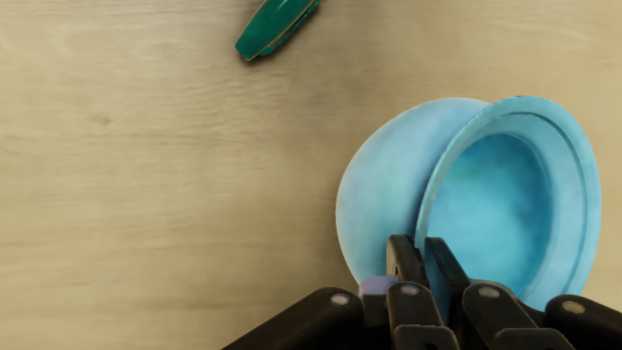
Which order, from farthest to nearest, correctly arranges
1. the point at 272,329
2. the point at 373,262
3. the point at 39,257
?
the point at 39,257, the point at 373,262, the point at 272,329

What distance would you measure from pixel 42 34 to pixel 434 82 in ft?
0.76

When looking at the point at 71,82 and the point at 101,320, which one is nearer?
the point at 71,82

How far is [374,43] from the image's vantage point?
0.951 feet

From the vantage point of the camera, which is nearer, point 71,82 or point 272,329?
point 272,329

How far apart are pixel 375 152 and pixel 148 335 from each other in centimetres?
21.4

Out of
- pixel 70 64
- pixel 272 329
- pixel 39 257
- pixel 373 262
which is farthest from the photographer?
pixel 39 257

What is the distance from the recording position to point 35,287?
0.29 m

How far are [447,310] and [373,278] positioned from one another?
0.02 meters

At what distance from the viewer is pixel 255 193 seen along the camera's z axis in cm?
30.0

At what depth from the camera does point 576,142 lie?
0.19 m

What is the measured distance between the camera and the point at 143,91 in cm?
27.9

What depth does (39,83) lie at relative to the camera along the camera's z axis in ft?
0.89

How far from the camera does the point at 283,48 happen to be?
0.28 metres

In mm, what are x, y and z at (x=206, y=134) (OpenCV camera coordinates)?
(-63, -25, 289)

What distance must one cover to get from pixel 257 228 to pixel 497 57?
7.29 inches

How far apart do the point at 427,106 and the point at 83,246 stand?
225 millimetres

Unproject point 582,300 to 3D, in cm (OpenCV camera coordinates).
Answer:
(6.7, 3.1, 11.9)

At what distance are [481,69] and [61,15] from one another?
0.821ft

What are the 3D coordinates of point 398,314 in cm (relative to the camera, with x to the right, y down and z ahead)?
(2.0, 3.2, 11.1)

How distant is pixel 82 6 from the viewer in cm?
26.6

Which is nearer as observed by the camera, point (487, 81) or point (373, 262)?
point (373, 262)

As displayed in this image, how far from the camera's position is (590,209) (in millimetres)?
200
